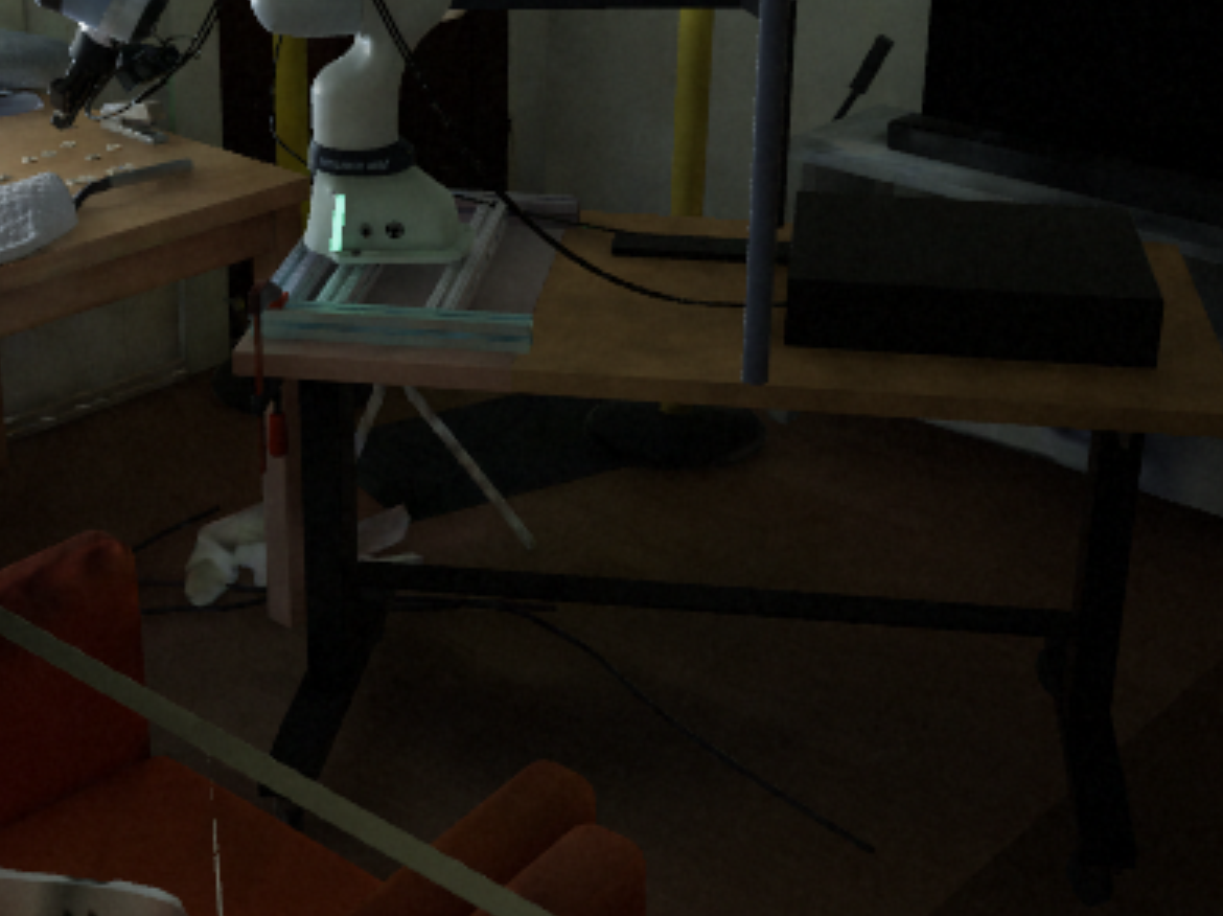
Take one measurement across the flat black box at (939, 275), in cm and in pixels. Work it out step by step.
Physical size ≈ 44.9 cm
Edge pixels: (787, 267), (1160, 289)
Size in the image = √((1160 − 787)² + (289 − 267)²) = 374 px
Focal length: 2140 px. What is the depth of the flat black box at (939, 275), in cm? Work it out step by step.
Depth = focal length × physical size / size in the image = 2140 × 44.9 / 374 = 256.9 cm
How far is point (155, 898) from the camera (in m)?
1.478
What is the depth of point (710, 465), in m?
3.970
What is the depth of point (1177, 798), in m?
3.022
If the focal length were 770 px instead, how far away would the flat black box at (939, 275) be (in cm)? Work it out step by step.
Depth = focal length × physical size / size in the image = 770 × 44.9 / 374 = 92.4 cm
